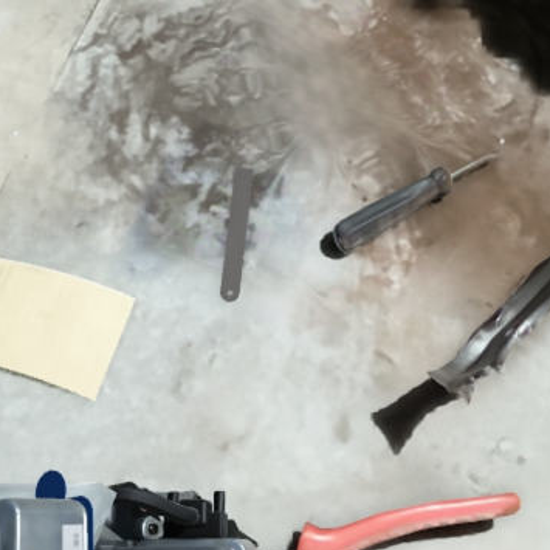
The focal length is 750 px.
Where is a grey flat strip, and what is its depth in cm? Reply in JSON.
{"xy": [240, 182], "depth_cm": 50.4}
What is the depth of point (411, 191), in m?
0.48
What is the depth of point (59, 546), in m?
0.18
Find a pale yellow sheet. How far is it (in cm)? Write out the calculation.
Location: (82, 316)
Opposite edges: (25, 374), (58, 271)
Span in pixels = sqrt((58 - 25)^2 + (374 - 271)^2) = 108 px
Actual span: about 6.9 cm
Distance from the camera = focal length * actual span / span in pixels = 750 * 6.9 / 108 = 47.9 cm
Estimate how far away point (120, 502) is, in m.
0.25
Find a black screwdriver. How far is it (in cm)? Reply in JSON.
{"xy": [383, 209], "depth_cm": 47.7}
